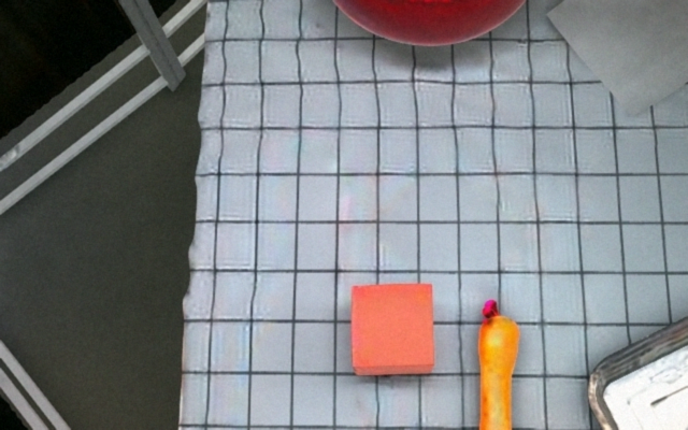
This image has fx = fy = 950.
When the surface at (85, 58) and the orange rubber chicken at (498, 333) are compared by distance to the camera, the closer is the orange rubber chicken at (498, 333).
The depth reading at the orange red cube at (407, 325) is 80 cm.
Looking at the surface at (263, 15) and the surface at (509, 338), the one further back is the surface at (263, 15).
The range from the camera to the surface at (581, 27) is 94 cm.
